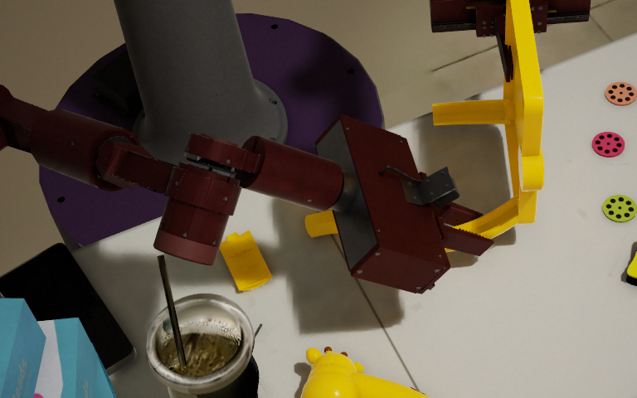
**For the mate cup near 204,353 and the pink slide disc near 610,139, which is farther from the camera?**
the pink slide disc

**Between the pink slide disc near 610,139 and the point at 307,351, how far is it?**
16.2 in

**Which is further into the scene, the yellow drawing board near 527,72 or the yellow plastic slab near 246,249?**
the yellow plastic slab

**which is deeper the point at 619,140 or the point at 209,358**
the point at 619,140

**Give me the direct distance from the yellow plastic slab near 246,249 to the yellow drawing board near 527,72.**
14.0 in

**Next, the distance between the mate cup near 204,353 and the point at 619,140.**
20.2 in

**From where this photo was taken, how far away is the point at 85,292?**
46.8 in

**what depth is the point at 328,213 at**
47.3 in

